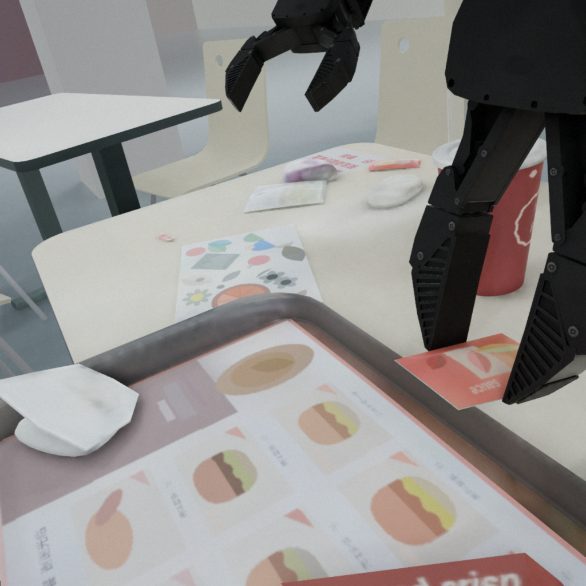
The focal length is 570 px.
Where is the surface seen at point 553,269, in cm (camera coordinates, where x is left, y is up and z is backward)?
(-10.9, 1.0, -23.8)

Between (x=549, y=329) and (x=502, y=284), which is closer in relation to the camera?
(x=549, y=329)

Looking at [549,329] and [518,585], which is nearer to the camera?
[518,585]

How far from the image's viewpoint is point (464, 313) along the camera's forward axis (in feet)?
1.014

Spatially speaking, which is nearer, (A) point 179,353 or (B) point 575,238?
(B) point 575,238

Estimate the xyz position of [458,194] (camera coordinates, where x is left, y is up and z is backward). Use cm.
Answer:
(-8.1, 4.8, -27.7)

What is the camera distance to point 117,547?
32.1cm

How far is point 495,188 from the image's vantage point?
0.280 meters

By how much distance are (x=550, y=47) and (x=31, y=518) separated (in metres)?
0.372

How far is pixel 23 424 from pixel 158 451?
0.353 feet

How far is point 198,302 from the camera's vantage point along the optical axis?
0.574m

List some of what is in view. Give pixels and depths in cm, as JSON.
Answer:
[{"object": "small red packet", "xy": [474, 377], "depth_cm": 27.6}, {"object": "white napkin", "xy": [75, 418], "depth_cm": 39.5}, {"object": "flat square package", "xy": [294, 198], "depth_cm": 79.4}]

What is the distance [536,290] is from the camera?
0.807 feet

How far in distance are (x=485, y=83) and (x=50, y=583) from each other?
331mm

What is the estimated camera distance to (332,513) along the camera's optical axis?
1.043 ft

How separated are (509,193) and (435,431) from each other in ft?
0.662

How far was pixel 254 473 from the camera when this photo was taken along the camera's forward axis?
35.3cm

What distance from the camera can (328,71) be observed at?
606 mm
